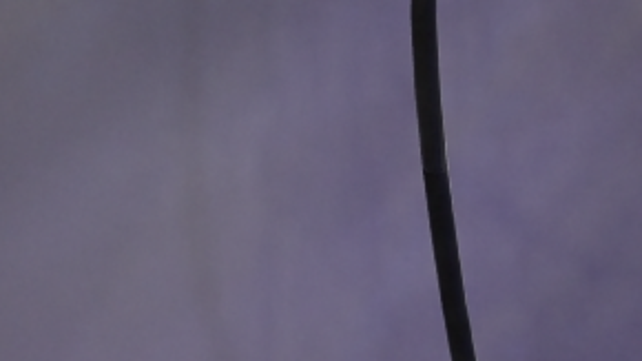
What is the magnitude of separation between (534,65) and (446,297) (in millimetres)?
109

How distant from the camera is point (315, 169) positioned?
3.002 ft

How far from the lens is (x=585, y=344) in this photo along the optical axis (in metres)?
1.029

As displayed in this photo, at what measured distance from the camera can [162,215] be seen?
2.928 feet

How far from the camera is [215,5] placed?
0.858 m

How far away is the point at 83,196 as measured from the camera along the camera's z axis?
87.2 cm

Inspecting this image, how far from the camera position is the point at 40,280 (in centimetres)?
88.1

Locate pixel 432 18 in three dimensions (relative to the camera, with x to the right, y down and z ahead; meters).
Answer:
(0.016, -0.024, 0.799)

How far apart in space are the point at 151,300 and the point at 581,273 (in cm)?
12.4

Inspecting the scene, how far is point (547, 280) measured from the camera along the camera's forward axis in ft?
3.281

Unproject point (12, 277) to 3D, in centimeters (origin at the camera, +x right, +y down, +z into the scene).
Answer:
(-5.0, 1.6, 87.5)

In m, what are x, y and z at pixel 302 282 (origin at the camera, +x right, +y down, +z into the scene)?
(-0.003, 0.018, 0.939)

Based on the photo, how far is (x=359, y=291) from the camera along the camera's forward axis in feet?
3.134

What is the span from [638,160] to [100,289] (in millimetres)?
135

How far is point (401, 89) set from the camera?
0.915 m
